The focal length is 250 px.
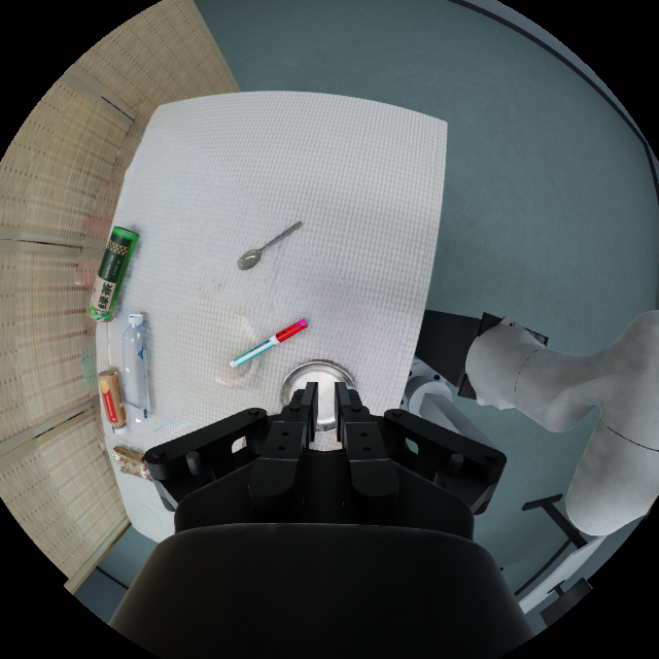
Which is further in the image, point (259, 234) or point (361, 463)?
point (259, 234)

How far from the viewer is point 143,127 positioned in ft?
1.698

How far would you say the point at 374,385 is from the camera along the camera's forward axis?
17.56 inches

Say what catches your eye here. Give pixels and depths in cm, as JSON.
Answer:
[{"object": "gray spoon", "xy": [252, 257], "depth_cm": 41.9}, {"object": "clear plastic bottle", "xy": [134, 387], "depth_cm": 40.2}, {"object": "brown bottle", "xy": [116, 405], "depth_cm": 43.0}, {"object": "green can", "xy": [112, 257], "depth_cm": 36.1}]

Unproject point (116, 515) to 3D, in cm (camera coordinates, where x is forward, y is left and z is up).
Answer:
(49.1, 74.3, -64.9)

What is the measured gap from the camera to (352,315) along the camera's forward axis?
1.412ft

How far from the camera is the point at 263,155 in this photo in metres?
0.393

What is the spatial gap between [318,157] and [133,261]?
438 millimetres

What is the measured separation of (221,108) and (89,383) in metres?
0.830

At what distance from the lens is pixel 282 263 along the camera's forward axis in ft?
1.379

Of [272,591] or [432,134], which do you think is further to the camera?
[432,134]

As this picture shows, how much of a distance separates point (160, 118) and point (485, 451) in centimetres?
79.5

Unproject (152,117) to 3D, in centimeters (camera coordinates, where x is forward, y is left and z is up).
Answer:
(37.1, 44.7, 53.6)

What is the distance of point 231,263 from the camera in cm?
42.1

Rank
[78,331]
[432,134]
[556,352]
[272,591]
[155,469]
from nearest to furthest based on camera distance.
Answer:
1. [272,591]
2. [155,469]
3. [556,352]
4. [432,134]
5. [78,331]

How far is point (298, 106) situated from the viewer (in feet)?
1.231

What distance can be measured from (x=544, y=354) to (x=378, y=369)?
0.919ft

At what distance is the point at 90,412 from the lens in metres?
0.504
